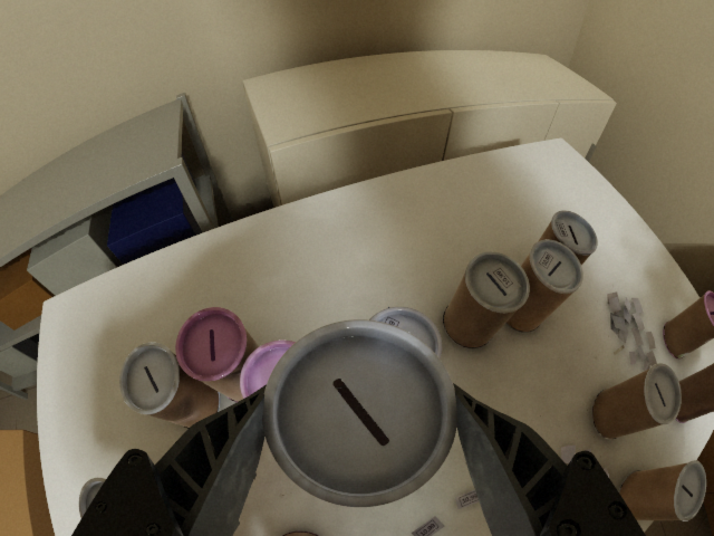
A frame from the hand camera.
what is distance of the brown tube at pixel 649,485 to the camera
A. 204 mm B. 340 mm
A
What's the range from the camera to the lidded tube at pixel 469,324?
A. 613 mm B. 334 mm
B
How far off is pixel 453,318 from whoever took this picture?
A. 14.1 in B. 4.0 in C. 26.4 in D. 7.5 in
A
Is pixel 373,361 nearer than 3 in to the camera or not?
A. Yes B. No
B
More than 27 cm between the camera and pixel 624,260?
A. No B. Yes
B
